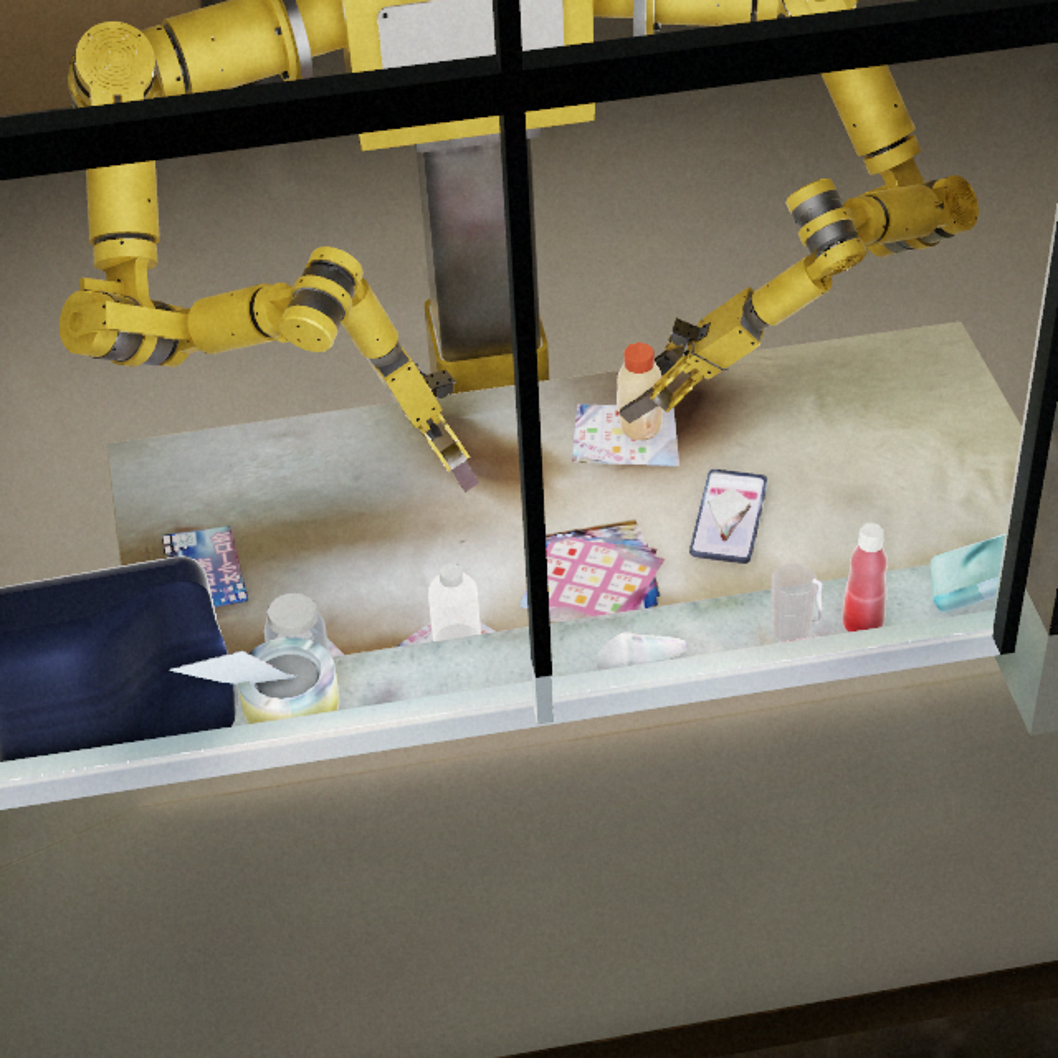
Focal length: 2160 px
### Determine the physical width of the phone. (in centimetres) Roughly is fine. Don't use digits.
Eight centimetres.

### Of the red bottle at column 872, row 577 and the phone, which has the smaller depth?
The red bottle.

